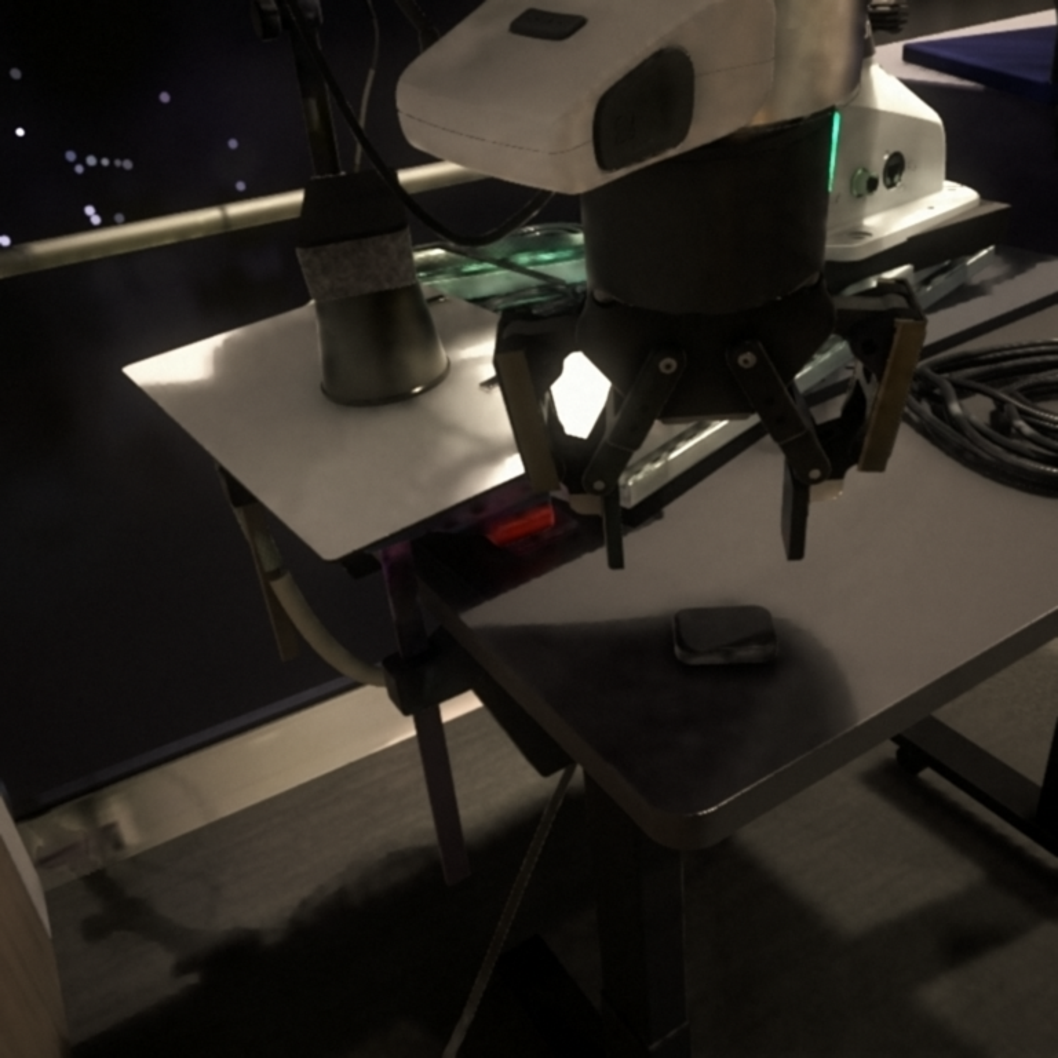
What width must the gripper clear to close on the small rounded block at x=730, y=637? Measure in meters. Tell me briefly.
About 0.042 m.
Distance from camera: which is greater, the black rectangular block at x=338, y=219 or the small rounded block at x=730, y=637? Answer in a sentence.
The black rectangular block is farther.
